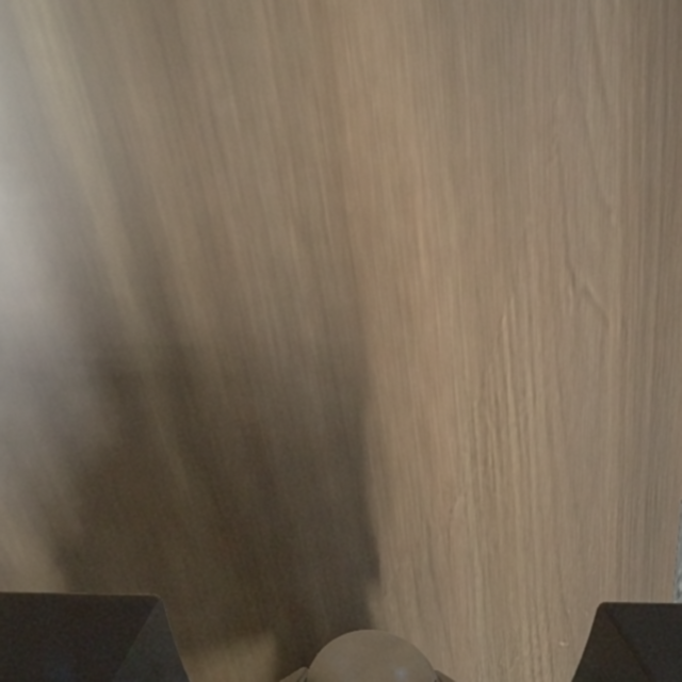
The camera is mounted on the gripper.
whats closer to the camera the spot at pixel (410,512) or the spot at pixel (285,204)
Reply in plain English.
Looking at the spot at pixel (410,512) and the spot at pixel (285,204), the camera sits closer to the spot at pixel (285,204).
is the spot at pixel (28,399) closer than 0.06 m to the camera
No.
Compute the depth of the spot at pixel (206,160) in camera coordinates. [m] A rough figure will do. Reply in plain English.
The spot at pixel (206,160) sits 0.12 m from the camera.
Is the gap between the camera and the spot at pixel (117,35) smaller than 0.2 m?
Yes.
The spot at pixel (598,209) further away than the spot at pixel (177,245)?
Yes.
